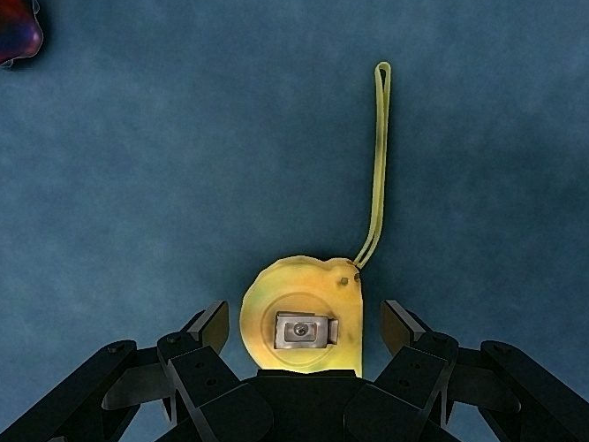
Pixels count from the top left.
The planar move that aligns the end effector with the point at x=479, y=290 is 4.4 inches to the right and 0.3 inches up.
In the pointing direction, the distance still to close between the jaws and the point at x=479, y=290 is 0.7 inches.
